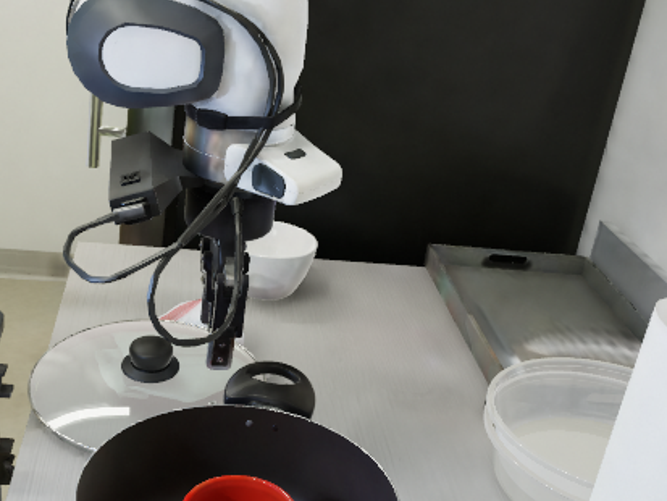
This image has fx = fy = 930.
(1) I'd like the distance from the camera to the surface at (566,20). Measure in cm. Number only.
Solution: 138
(2) What's the range from the camera to the surface at (369,191) in cm? Number only.
Solution: 145
(3) Roughly how far is the surface at (204,117) from the surface at (369,191) in the actual scene in cm? Number only.
Solution: 76
(4) distance from camera to the surface at (343,330) in cm? Number only.
Solution: 120
